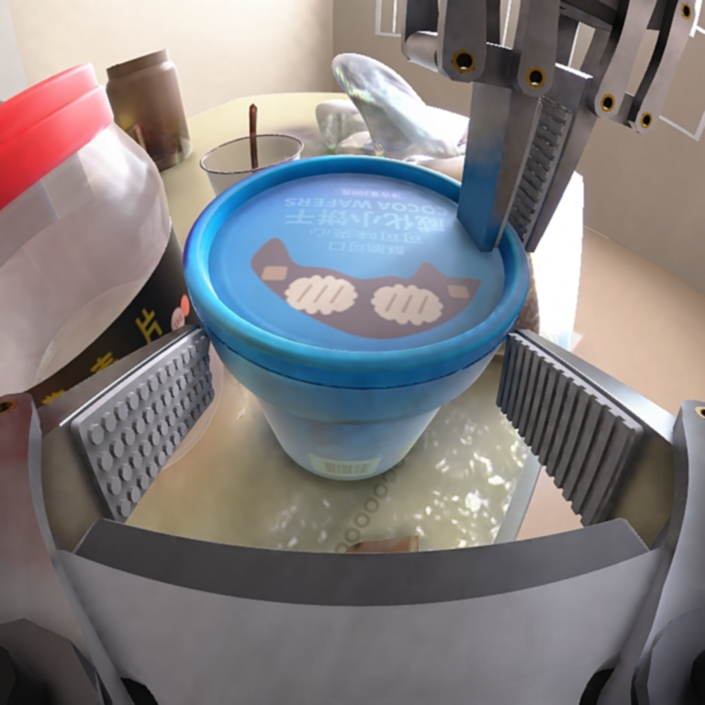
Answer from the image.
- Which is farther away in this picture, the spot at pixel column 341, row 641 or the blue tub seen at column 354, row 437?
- That would be the blue tub seen at column 354, row 437.
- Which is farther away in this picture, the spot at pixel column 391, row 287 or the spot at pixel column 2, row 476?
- That would be the spot at pixel column 391, row 287.
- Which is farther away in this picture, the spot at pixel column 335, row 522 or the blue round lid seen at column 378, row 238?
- That would be the spot at pixel column 335, row 522.
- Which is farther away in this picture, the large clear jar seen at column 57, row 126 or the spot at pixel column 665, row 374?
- That would be the spot at pixel column 665, row 374.
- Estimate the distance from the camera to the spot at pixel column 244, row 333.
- Depth: 8.0 centimeters.
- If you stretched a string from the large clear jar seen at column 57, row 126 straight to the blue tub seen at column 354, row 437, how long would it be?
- 14.9 centimeters or so.
